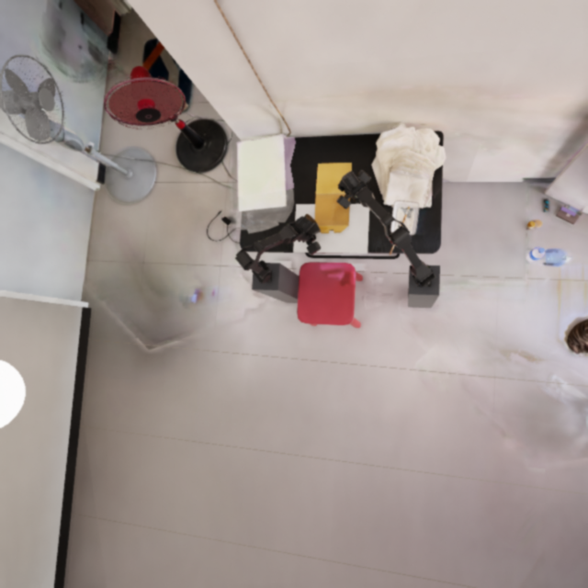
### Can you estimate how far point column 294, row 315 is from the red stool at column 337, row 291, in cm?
56

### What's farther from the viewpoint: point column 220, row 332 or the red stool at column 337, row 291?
point column 220, row 332

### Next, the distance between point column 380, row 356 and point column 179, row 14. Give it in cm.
212

